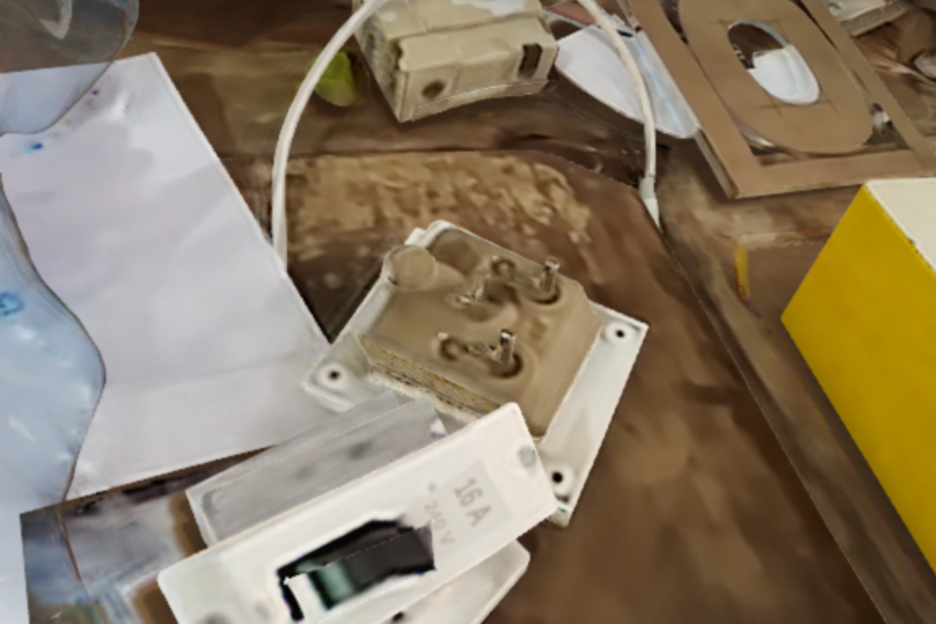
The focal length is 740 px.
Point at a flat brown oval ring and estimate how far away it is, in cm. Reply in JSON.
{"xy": [786, 127], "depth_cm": 29.8}
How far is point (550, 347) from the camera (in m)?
0.178
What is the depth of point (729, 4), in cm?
32.6
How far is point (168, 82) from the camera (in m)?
0.245
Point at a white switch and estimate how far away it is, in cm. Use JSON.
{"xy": [339, 556], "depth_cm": 12.1}
